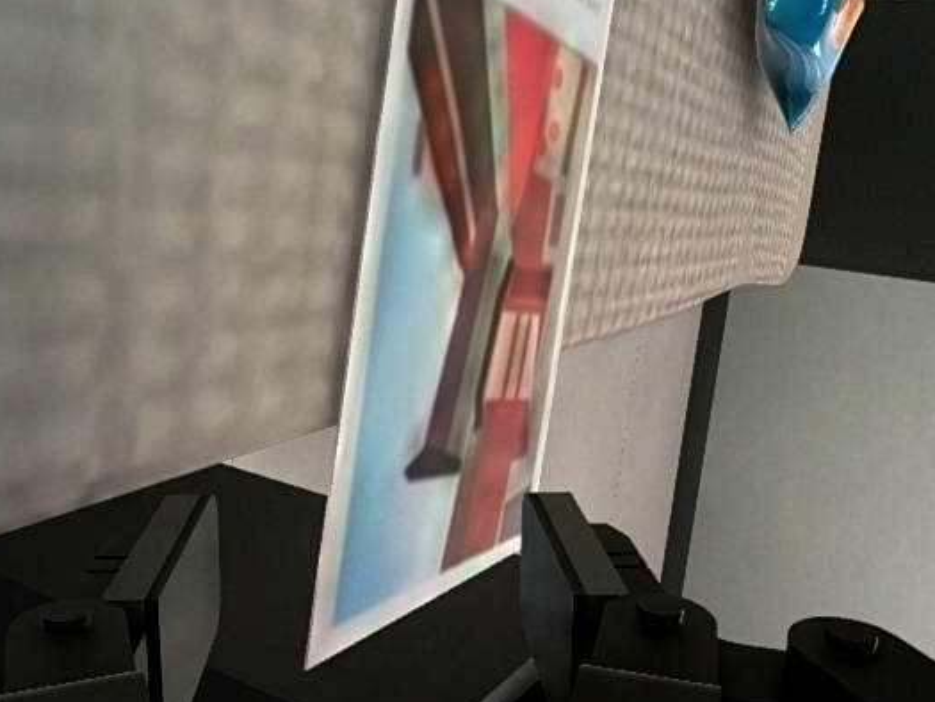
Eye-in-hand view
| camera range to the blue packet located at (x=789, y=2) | 12.3 inches. |
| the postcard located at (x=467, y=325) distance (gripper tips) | 2.2 inches. |
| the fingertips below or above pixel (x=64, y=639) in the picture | Above. |
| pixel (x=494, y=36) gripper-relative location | Right 0.9 inches, then up 3.2 inches, then forward 1.7 inches. |
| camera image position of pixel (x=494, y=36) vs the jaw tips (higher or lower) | Higher. |
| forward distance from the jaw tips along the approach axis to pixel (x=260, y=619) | 4.4 inches. |
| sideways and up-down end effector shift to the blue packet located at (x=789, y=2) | Right 5.2 inches, then up 4.1 inches. |
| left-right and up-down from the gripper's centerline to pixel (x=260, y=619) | Left 1.2 inches, then down 2.6 inches. |
